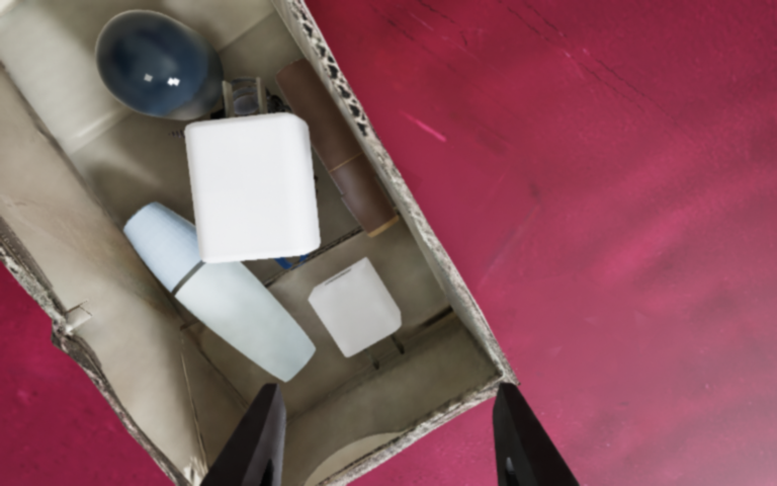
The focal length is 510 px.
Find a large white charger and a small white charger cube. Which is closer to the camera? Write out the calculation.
Large white charger: pixel (252, 178), depth ~ 17.7 cm
Small white charger cube: pixel (348, 304), depth ~ 20.1 cm
Comparison: 17.7 < 20.1
Answer: large white charger
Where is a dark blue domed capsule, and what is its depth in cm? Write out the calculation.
Position in the image: (176, 88)
Edges: (136, 111), (181, 22)
Span in the image = sqrt((181 - 136)**2 + (111 - 22)**2) = 100 px
Physical span ~ 3.4 cm
Depth = focal length * physical span / span in the image = 510 * 3.4 / 100 = 17.3 cm
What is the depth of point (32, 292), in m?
0.156
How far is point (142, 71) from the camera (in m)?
0.167
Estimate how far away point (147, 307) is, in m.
0.205
